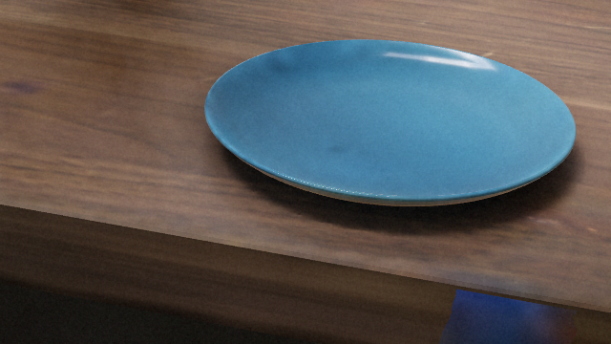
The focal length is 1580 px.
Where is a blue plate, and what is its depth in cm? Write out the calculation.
Location: (367, 92)
Endpoints: (204, 107), (575, 138)
Size in pixels = √((575 − 204)² + (138 − 107)²) = 372 px
Actual size ≈ 9.9 cm
Distance = focal length × actual size / size in pixels = 1580 × 9.9 / 372 = 42.0 cm
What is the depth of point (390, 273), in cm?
37.0
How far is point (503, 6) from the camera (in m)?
0.525
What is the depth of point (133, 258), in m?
0.387
